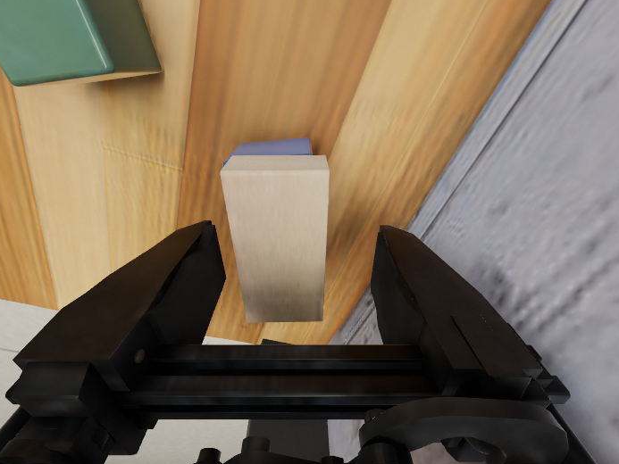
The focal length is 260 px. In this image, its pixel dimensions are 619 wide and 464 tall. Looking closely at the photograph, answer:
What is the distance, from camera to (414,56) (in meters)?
0.092

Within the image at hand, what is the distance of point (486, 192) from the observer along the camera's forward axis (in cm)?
9.0

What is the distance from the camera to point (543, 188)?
72 mm

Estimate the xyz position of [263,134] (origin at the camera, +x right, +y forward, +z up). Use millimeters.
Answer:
(-19, 105, 40)

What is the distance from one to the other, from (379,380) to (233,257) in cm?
10.5

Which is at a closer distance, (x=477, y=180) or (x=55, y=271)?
(x=477, y=180)

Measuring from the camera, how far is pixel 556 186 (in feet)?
0.225

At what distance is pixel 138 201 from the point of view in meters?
0.120

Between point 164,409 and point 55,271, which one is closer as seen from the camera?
point 164,409

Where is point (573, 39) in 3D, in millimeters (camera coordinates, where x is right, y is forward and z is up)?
(76, 74, 56)

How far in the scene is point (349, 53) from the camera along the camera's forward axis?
0.090 metres

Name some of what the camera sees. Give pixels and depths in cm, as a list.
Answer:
- natural wooden plank [273, 268]: 8.5 cm

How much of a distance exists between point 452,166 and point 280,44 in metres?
0.083

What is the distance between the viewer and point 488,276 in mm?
81

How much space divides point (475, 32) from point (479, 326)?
99mm

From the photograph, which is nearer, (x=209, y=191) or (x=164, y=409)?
(x=164, y=409)

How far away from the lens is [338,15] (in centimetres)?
8.5

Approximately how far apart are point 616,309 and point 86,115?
0.167 metres
